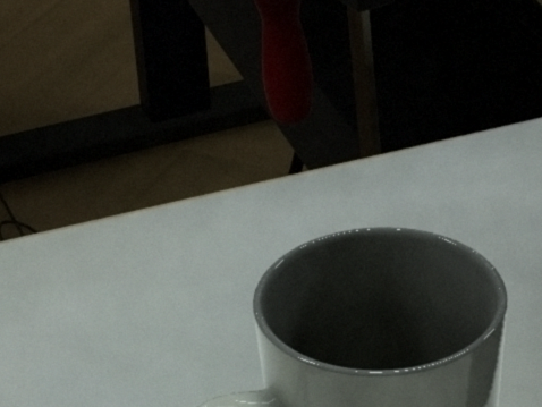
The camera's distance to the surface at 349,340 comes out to 0.7m.
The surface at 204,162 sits 2.3m from the camera.
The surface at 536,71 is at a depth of 1.3m.
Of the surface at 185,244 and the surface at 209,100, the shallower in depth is the surface at 185,244.
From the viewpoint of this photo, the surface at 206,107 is 2.3m away.
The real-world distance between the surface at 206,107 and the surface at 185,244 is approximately 1.5m.
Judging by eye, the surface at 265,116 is 2.4m from the camera.
